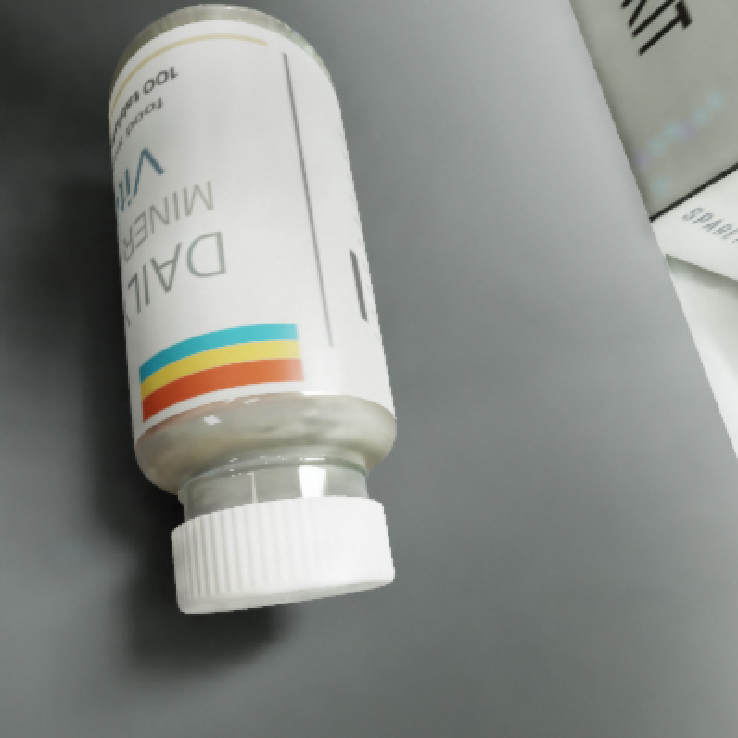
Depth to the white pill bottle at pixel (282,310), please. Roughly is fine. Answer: Roughly 9 cm.
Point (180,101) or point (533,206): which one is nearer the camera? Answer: It looks like point (180,101) is nearer.
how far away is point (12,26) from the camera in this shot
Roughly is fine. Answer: Point (12,26) sits about 15 cm away.
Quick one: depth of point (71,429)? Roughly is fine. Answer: The camera is 11 cm from point (71,429).
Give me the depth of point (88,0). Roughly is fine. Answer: Estimated at 17 cm.
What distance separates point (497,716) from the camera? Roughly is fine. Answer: 14 cm.
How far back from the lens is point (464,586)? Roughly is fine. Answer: About 16 cm from the camera.
